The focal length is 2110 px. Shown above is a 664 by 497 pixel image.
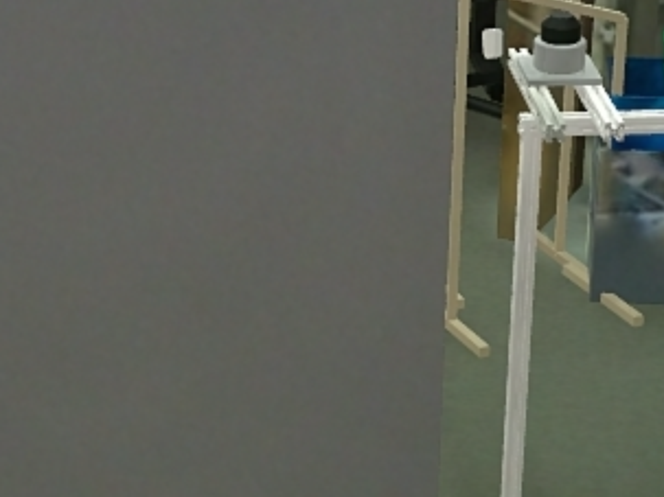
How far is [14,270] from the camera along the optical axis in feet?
6.551

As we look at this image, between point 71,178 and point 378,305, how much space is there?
32.3cm

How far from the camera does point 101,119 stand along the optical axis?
6.380 ft

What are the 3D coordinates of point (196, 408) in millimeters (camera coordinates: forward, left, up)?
(2075, 134, -158)

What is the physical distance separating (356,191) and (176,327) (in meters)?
0.220

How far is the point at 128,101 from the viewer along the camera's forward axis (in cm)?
194.0

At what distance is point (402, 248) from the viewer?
79.69 inches

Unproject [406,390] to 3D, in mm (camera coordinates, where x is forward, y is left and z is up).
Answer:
(2087, -74, -141)

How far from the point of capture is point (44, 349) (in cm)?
203.3

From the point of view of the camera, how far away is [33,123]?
1940 mm

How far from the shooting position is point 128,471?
209.7 cm

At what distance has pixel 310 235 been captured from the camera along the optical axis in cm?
201.0

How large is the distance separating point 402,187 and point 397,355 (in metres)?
0.178

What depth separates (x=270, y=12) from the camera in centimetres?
191.8

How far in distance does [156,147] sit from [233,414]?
11.54 inches

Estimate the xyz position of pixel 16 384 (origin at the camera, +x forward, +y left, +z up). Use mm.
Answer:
(2046, 309, -133)
